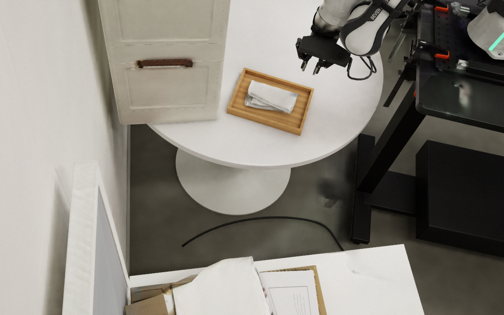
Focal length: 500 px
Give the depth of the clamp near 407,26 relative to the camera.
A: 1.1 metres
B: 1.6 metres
B

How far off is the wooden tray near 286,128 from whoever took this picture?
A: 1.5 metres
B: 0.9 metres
A

